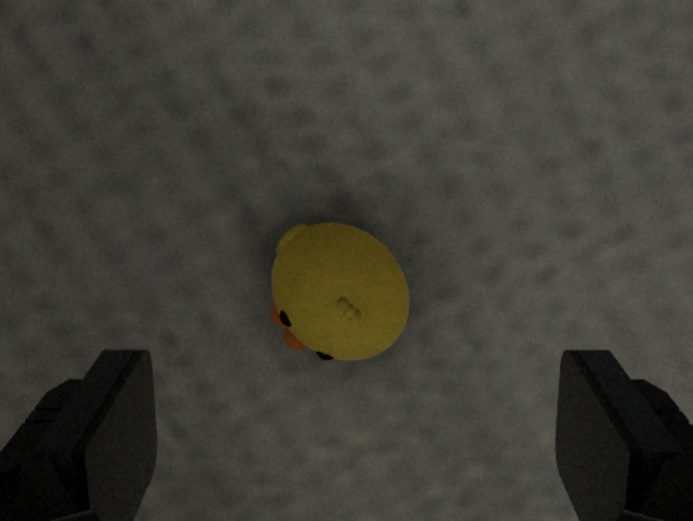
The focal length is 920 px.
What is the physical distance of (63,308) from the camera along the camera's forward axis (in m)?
0.239

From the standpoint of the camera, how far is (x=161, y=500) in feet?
0.836

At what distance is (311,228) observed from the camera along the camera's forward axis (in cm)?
21.1

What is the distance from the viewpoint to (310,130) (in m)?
0.225

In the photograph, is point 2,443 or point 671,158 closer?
point 671,158

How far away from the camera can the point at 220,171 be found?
0.747 feet

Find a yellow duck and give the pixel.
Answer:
(360, 296)

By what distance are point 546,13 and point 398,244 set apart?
0.066 m

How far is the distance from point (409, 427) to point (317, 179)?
0.236 feet

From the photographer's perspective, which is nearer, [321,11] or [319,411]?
[321,11]

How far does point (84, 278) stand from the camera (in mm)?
236

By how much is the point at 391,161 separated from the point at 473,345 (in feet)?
0.175

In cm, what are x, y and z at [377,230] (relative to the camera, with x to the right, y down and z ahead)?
(0.8, -0.8, 23.2)

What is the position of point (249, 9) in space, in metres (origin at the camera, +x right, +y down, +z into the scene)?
(-0.023, -0.059, 0.216)

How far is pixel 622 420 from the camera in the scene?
12.2 centimetres

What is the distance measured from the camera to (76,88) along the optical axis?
222 millimetres

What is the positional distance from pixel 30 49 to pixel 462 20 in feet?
0.338

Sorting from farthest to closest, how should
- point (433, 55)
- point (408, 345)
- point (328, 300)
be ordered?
point (408, 345), point (433, 55), point (328, 300)
